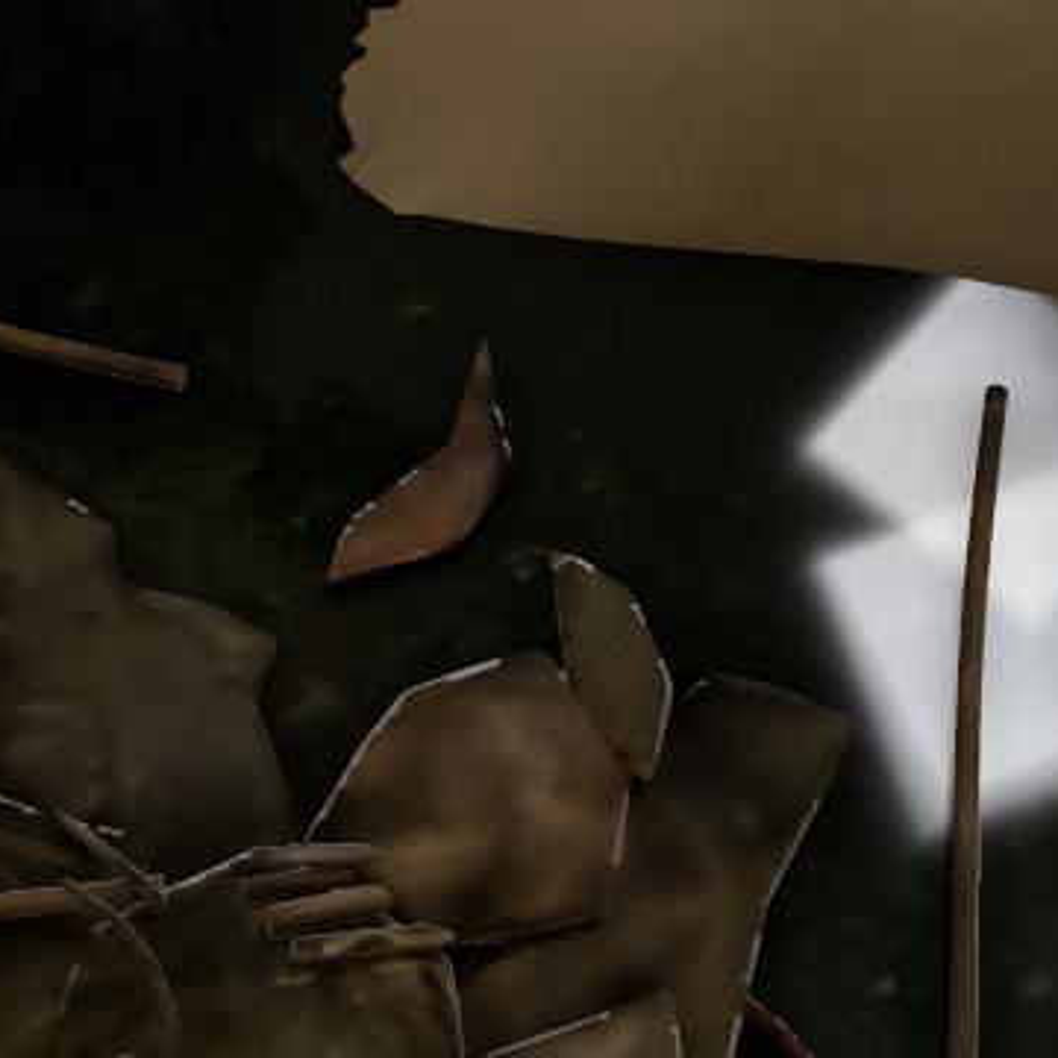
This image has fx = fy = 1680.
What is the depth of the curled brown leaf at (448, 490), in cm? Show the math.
Physical size: about 1.4 cm
Endpoints: (417, 468), (481, 515)
Apparent size = sqrt((481 - 417)^2 + (515 - 468)^2) = 79 px
Distance from the camera = focal length * physical size / apparent size = 1680 * 1.4 / 79 = 29.8 cm
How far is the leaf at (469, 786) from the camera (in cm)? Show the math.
Physical size: about 4.6 cm
Endpoints: (387, 713), (608, 911)
Apparent size = sqrt((608 - 387)^2 + (911 - 713)^2) = 297 px
Distance from the camera = focal length * physical size / apparent size = 1680 * 4.6 / 297 = 26.0 cm
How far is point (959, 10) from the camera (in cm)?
30.8
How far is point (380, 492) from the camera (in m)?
0.30
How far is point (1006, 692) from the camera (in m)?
0.29
